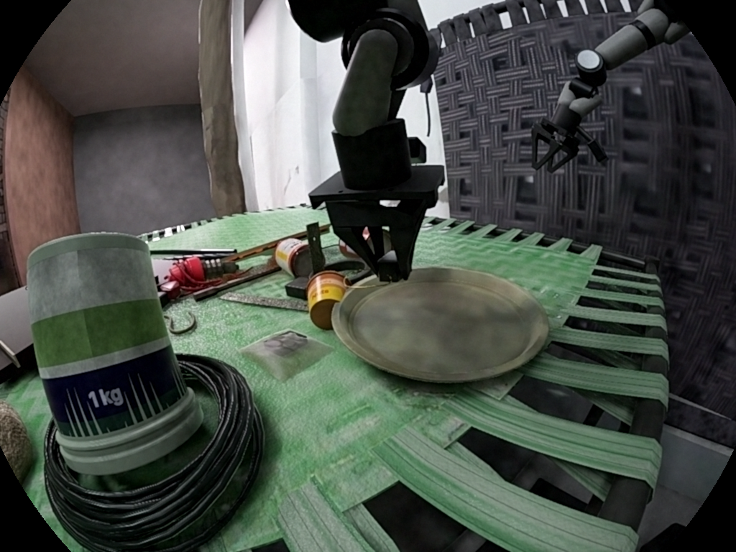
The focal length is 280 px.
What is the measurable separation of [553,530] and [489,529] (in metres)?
0.029

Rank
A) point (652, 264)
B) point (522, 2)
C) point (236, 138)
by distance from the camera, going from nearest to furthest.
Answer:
1. point (652, 264)
2. point (522, 2)
3. point (236, 138)

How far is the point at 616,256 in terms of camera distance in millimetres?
424

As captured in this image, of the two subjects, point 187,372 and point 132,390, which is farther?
point 187,372

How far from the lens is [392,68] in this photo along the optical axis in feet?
0.438

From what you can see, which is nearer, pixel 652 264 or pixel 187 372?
pixel 187 372

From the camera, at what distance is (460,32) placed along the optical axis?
1.982 ft

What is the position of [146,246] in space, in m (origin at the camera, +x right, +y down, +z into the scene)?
(-0.143, -0.019, 0.140)

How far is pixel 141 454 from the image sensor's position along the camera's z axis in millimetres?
86

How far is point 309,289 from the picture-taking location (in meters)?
0.329

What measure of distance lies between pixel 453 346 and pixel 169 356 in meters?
0.220

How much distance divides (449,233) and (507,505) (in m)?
0.668

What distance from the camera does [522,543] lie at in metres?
0.063

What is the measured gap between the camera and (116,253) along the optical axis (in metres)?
0.107

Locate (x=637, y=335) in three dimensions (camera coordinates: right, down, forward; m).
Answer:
(0.303, 0.066, 0.204)

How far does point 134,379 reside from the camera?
0.330ft

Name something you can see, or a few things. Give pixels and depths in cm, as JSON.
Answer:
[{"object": "small translucent packet", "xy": [279, 356], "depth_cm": 24.3}, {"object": "round tray", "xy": [460, 319], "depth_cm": 27.5}, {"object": "black wire coil", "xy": [189, 500], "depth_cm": 7.8}]

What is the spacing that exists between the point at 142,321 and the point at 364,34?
20.2cm
